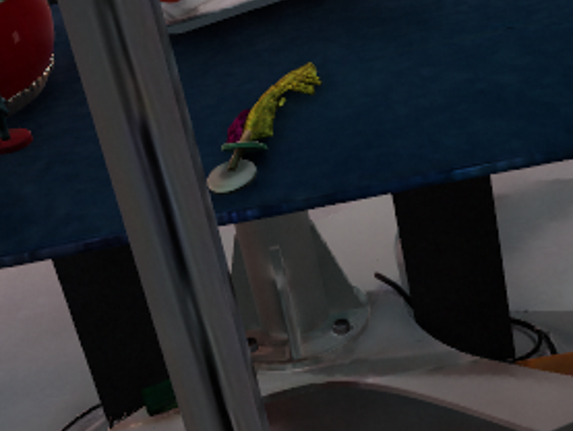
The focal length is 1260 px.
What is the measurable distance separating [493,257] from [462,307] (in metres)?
0.10

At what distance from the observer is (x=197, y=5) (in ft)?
4.50

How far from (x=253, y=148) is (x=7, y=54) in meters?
0.29

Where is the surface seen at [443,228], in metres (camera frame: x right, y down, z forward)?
(0.224, 0.019, 1.781)

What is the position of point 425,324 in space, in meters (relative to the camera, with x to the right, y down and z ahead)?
(0.206, 0.161, 1.863)

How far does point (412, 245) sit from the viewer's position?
1797mm

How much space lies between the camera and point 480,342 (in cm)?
187.5

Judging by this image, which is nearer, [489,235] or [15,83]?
[15,83]

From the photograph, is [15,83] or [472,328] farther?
[472,328]

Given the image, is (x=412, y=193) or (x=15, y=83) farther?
(x=412, y=193)

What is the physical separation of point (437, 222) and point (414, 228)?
0.03 metres

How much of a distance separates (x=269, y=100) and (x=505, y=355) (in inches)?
36.42

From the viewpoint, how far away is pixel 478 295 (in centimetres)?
183.4

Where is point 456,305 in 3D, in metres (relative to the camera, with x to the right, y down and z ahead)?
(0.250, 0.133, 1.844)

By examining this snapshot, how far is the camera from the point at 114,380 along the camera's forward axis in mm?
1936

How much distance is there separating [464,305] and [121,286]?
0.50 m

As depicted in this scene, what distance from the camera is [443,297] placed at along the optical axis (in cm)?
183.8

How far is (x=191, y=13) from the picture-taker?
4.439 ft

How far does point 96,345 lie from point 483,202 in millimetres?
618

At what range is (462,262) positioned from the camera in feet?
5.93

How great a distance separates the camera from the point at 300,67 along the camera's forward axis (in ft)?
3.71
